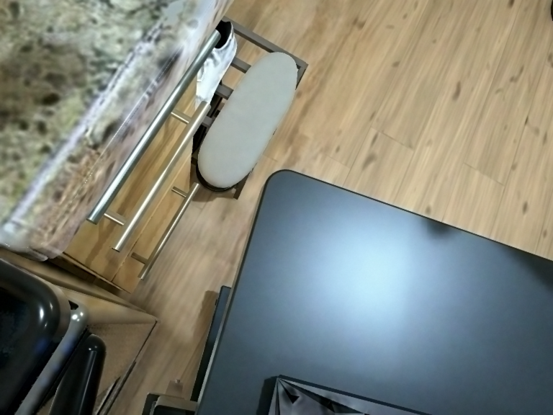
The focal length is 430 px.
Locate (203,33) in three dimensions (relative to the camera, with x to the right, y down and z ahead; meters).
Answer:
(-0.047, -0.111, 0.277)

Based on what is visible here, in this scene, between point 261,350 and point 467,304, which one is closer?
point 261,350

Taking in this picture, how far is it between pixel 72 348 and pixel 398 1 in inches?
59.65

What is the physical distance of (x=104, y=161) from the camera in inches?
9.00

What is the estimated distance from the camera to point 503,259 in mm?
350

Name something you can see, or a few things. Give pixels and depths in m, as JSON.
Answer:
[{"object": "grey oval board", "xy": [246, 111], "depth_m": 0.798}]

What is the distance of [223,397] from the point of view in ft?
0.90

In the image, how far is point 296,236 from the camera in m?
0.32

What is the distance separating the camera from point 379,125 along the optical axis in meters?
1.28

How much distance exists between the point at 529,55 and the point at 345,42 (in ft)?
2.19

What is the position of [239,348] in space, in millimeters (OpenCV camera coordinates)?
(-24, 93, 285)

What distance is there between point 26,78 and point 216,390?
212 mm

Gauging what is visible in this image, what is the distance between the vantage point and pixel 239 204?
1.13 meters

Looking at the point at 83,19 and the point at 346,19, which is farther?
the point at 346,19

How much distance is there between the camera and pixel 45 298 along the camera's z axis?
0.469 feet

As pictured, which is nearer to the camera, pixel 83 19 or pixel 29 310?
pixel 29 310

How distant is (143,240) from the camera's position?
719 millimetres

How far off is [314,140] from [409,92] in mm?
362
